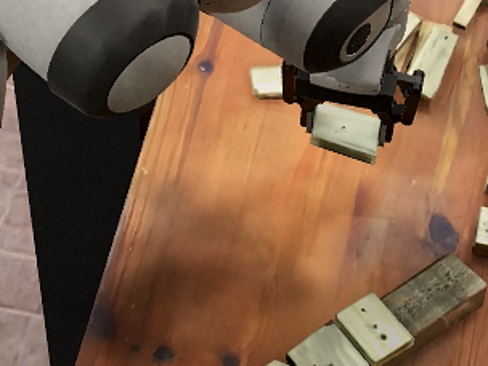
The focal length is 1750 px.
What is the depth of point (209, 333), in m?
1.703
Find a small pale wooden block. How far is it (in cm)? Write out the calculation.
Pixel: (331, 122)
Endpoints: (314, 123), (378, 142)
Apparent size = sqrt((378 - 314)**2 + (142 - 123)**2) = 67 px
True size ~ 6.7 cm
Depth = focal length * true size / apparent size = 1750 * 6.7 / 67 = 175.0 cm
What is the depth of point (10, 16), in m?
1.092
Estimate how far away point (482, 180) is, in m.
1.838
